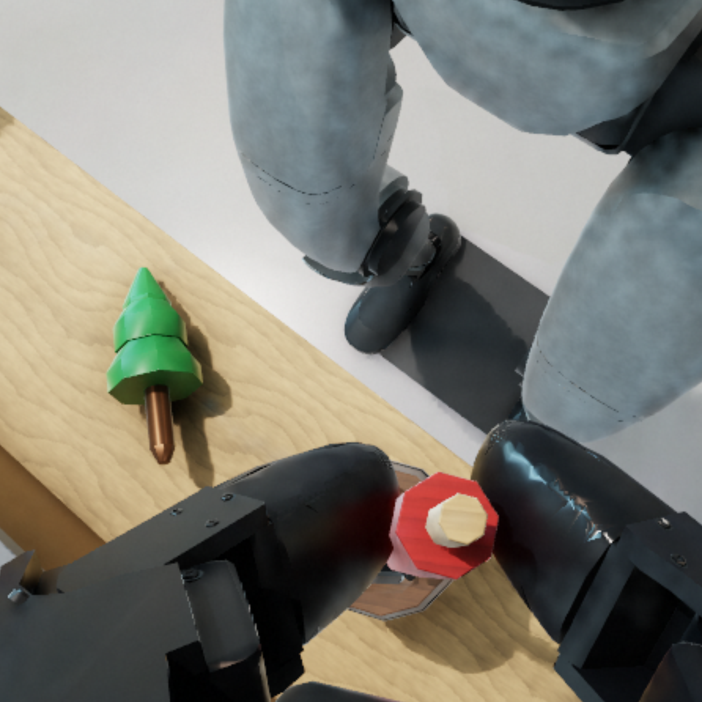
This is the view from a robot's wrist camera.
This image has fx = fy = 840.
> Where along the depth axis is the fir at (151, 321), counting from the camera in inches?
approx. 10.6 in
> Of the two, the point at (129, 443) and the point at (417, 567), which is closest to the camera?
the point at (417, 567)
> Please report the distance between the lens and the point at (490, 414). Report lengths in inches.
approx. 40.7 in
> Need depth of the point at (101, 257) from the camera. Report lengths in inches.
approx. 11.8 in
